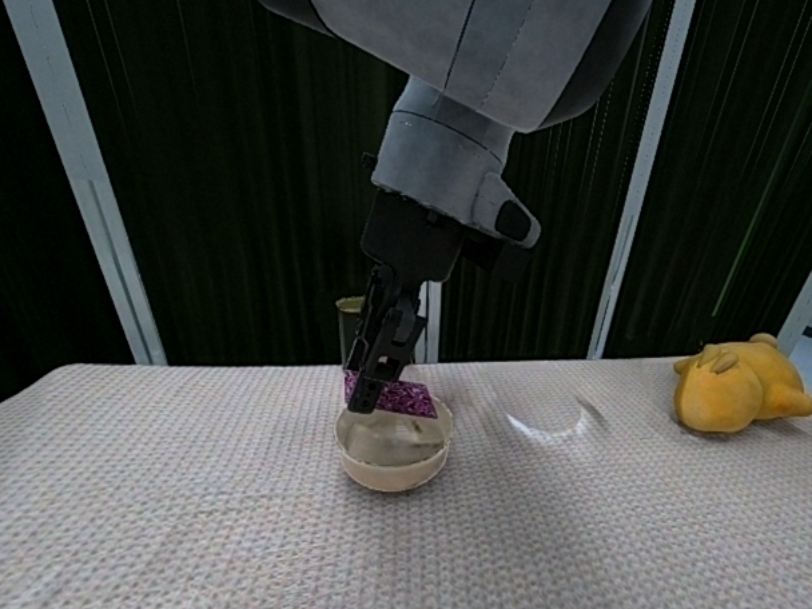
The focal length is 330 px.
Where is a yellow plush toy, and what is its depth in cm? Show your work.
Location: (728, 402)
Edges: (674, 398), (798, 371)
Size in pixels = sqrt((798 - 674)^2 + (398 - 371)^2) = 127 px
Real size: about 16.6 cm
Depth = focal length * real size / size in pixels = 330 * 16.6 / 127 = 43.1 cm
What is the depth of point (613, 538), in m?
0.294
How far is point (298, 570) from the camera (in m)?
0.252
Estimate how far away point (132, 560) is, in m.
0.250
